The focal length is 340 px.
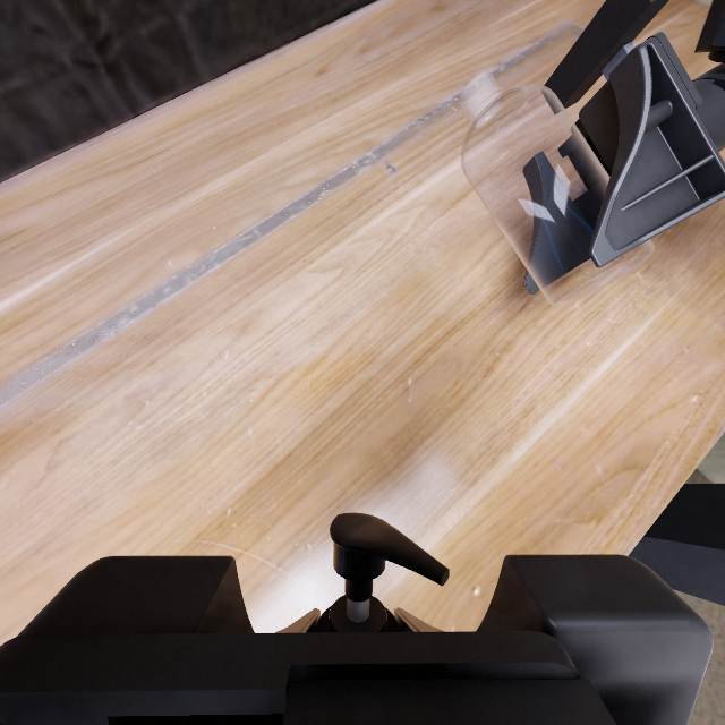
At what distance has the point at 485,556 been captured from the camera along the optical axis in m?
0.273

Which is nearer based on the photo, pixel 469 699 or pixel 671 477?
pixel 469 699

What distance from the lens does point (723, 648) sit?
0.962m

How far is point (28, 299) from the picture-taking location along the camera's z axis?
0.354m

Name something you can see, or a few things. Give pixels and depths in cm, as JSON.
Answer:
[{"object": "clear dispenser bottle", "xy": [519, 163], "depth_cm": 21.7}]

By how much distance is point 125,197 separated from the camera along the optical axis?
0.403m

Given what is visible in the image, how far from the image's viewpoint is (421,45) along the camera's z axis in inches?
20.10

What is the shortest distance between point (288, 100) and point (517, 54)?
350 millimetres

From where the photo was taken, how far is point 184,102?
463mm

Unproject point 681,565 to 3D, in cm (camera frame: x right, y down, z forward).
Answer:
(56.8, 36.2, 59.8)

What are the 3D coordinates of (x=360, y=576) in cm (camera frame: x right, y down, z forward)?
(-0.1, 6.7, 10.6)

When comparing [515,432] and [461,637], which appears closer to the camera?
[461,637]

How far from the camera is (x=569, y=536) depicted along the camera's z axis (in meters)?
0.278

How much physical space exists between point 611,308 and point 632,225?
0.584ft

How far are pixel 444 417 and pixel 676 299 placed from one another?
287 millimetres

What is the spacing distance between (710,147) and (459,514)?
0.291 meters

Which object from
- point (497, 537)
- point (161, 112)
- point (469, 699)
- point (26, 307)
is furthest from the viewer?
point (161, 112)

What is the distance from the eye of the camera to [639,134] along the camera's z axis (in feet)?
0.641
